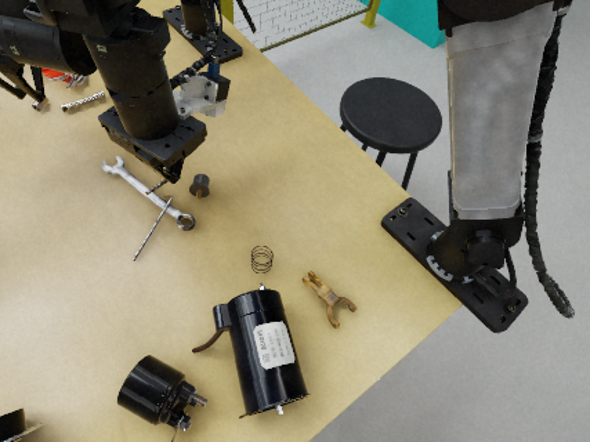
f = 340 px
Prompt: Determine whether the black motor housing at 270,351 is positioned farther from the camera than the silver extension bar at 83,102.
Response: no

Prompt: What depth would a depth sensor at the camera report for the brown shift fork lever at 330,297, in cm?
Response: 41.0

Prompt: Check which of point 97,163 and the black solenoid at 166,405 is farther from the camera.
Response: point 97,163

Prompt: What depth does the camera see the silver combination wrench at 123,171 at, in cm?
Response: 47.9

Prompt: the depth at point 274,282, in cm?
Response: 42.6

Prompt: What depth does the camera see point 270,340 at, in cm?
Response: 32.8

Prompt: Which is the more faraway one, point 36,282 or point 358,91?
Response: point 358,91

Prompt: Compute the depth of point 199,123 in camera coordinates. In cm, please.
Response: 36.4

